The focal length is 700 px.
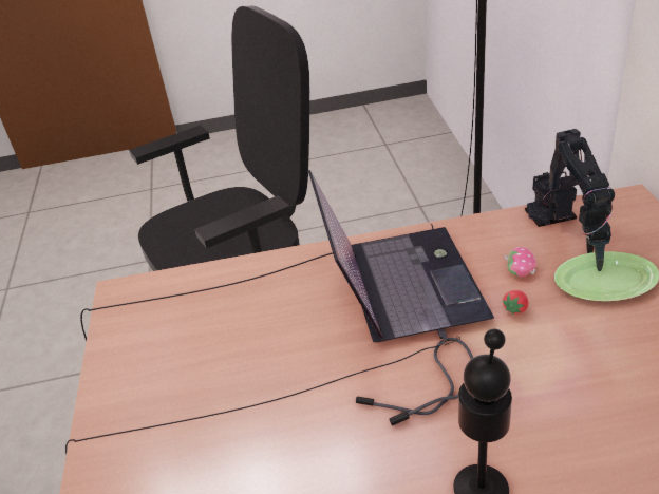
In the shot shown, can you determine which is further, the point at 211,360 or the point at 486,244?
the point at 486,244

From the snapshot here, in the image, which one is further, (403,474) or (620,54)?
(620,54)

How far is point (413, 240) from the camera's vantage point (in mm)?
1686

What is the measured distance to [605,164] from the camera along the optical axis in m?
2.03

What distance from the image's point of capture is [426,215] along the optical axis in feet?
10.02

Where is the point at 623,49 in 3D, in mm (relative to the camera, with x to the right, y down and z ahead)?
(765, -515, 1822)

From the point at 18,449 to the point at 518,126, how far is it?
2.09m

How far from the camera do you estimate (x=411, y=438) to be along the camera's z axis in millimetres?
1252

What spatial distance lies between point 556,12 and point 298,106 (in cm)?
89.0

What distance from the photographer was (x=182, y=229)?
7.569 feet

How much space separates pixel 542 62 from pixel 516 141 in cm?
42.6

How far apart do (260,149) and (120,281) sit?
2.399 ft

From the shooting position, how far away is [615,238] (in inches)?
64.62

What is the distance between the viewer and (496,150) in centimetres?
297.3

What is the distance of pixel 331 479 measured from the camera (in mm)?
1201

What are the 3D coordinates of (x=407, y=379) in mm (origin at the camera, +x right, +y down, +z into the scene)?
(151, 257, 1363)

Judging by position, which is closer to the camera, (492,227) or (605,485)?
(605,485)
